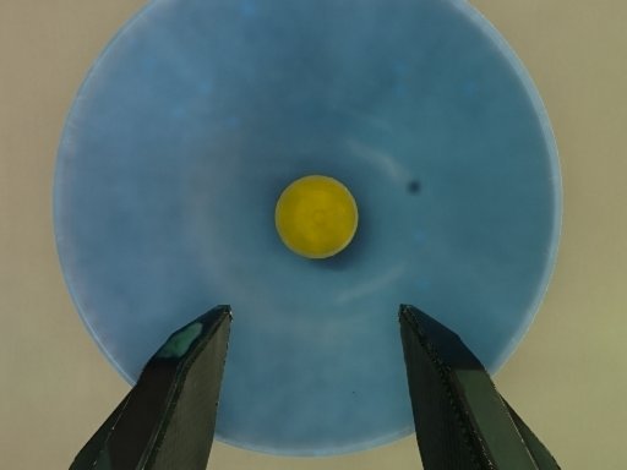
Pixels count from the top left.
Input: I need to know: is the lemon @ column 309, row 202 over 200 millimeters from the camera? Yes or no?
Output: No.
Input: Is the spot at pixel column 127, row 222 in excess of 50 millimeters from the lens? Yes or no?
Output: Yes.
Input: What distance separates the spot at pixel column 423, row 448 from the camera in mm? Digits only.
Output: 67
